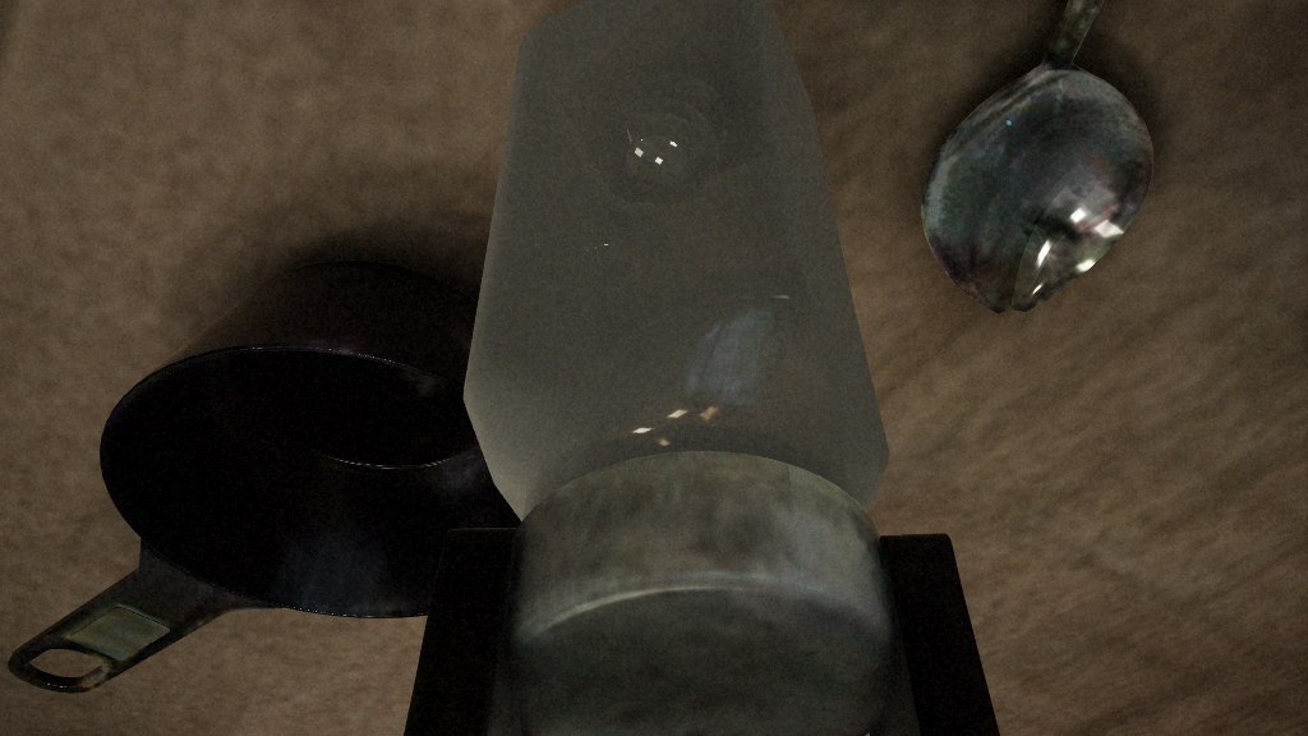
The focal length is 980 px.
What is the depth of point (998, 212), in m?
0.187
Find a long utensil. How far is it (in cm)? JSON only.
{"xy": [1016, 173], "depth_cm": 18.1}
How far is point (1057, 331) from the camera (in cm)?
21.4
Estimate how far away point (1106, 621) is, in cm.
30.1
